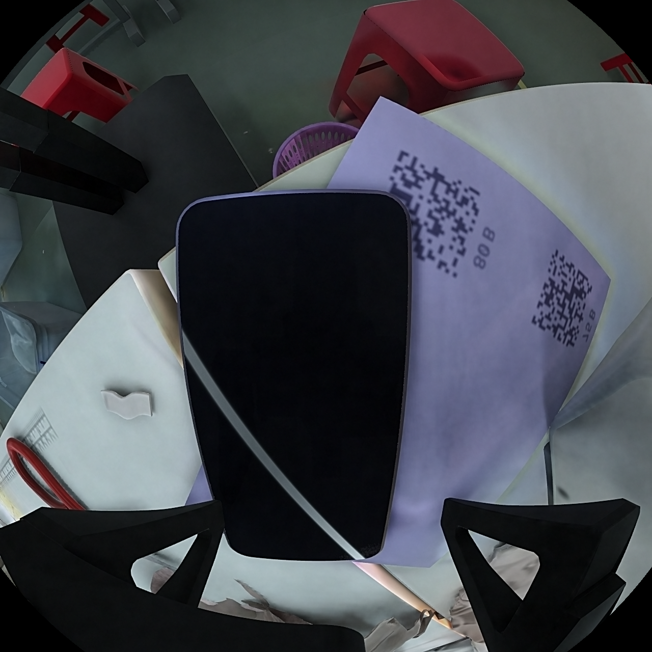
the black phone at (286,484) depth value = 0.096 meters
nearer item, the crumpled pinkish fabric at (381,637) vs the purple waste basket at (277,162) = the crumpled pinkish fabric
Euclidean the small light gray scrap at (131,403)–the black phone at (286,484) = 0.075 meters
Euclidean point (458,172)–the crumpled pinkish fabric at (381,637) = 0.292 meters
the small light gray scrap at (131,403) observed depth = 0.099 meters
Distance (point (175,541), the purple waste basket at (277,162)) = 0.687 meters
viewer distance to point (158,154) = 0.544 meters
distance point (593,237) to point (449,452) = 0.135 meters
